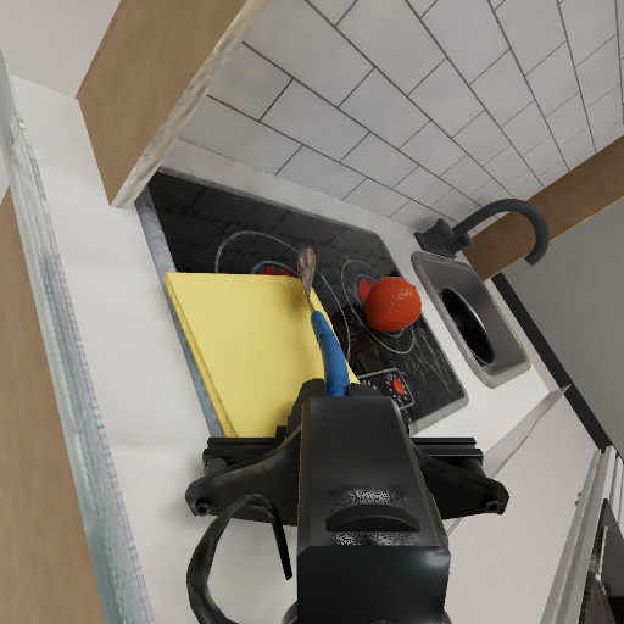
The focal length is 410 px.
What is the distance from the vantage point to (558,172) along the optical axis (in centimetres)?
58.2

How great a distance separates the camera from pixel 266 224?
0.281 m

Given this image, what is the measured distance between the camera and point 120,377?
15.6cm

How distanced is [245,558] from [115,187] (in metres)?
0.171

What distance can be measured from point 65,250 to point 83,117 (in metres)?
0.093

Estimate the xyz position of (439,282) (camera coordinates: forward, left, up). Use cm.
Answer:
(61.1, -19.0, 4.5)

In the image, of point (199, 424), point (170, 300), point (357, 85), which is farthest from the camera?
point (357, 85)

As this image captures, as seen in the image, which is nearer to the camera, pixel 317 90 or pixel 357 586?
pixel 357 586

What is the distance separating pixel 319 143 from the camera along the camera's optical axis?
1.074 feet

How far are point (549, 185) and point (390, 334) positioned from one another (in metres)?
0.455

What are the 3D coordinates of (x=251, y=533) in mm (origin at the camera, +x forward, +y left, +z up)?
(161, 24, -87)

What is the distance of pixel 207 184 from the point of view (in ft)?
0.842

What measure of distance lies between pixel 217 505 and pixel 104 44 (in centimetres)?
21.9

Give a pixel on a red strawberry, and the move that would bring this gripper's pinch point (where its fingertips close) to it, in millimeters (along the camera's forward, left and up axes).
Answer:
(393,296), offset (102, -46, 49)

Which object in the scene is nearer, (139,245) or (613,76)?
(139,245)

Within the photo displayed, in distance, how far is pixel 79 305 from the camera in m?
0.160

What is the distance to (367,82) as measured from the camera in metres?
0.291

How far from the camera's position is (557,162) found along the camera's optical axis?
1.804 feet

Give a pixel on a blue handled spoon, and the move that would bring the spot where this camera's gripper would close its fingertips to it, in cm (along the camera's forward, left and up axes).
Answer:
(340, 375), offset (-0.7, -0.1, 1.0)
